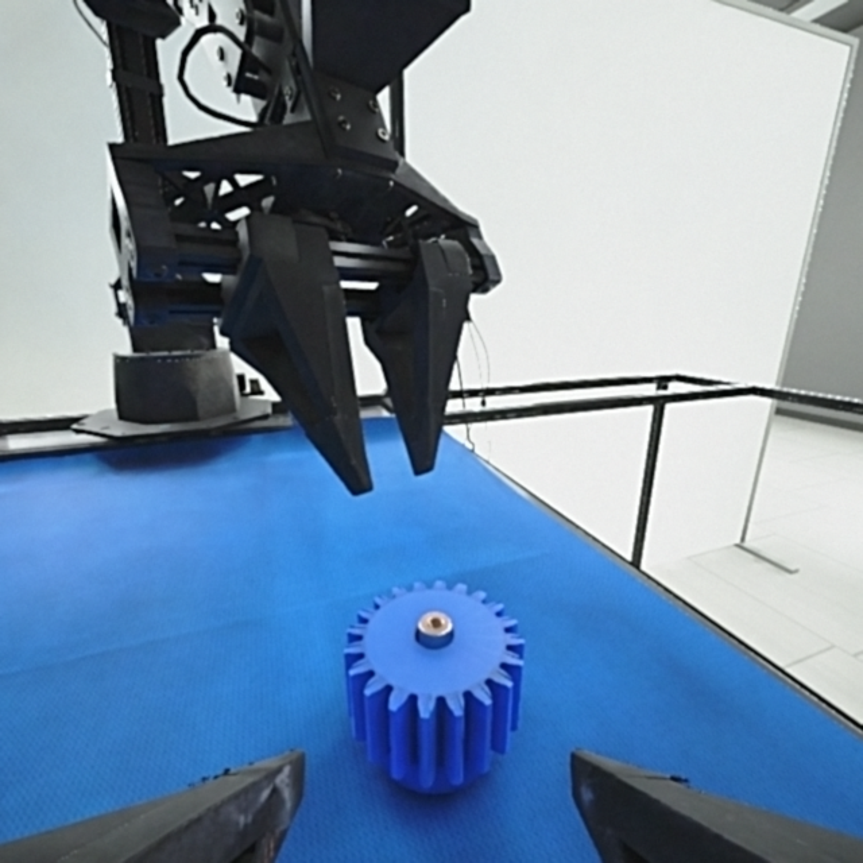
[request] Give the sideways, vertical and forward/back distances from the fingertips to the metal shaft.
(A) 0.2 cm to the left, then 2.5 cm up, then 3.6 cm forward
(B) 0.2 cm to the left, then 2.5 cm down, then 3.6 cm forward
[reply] A
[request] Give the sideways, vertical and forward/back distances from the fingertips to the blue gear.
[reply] 0.9 cm to the left, then 0.1 cm up, then 1.7 cm forward
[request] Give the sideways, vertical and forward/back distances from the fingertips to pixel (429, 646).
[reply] 0.2 cm to the left, then 1.9 cm up, then 3.1 cm forward
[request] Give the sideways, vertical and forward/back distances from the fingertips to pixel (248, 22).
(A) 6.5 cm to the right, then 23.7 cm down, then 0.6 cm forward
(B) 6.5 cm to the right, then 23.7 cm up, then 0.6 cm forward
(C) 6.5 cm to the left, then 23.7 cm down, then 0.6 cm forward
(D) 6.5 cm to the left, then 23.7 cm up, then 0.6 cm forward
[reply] D
